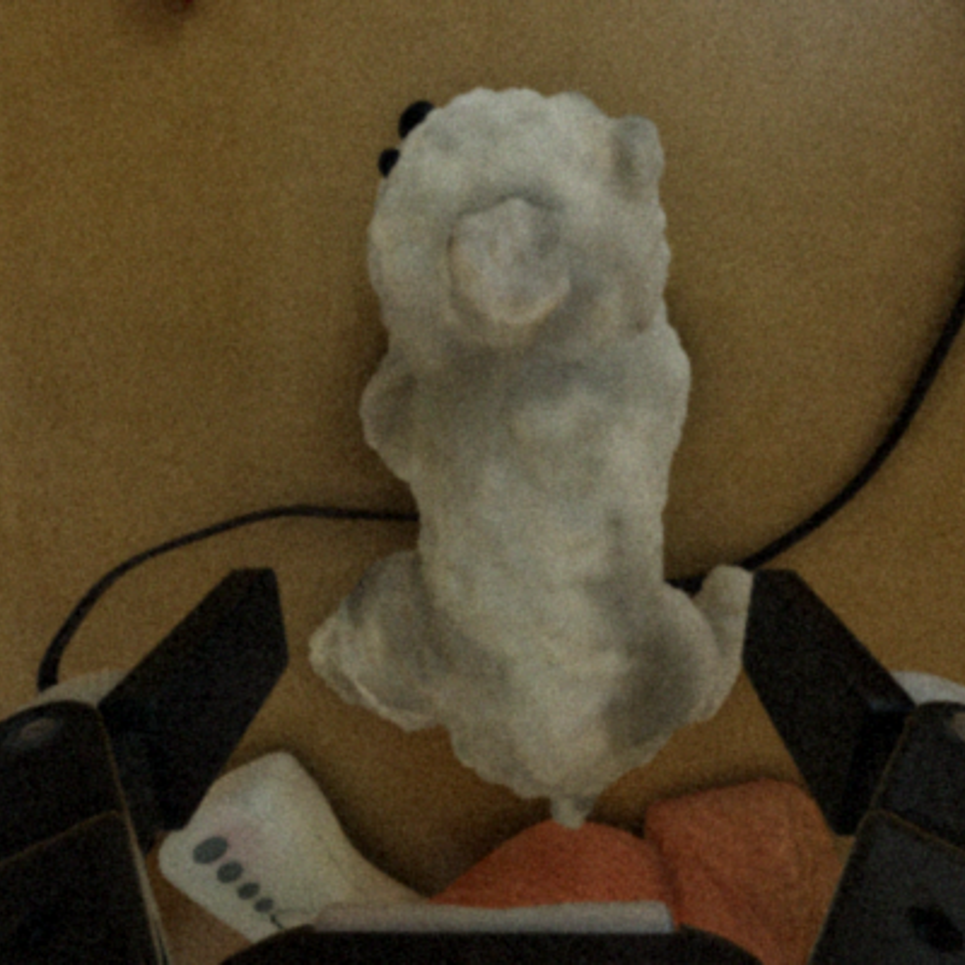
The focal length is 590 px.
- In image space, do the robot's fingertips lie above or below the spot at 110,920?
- The robot's fingertips appear above the spot at 110,920 in the picture.
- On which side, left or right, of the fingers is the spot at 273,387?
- With the gripper as reference, the spot at 273,387 sits to the left.
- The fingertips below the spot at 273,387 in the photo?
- Yes.
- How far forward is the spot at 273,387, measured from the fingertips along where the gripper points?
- To be level with the spot at 273,387, the gripper must still advance 8 centimeters.
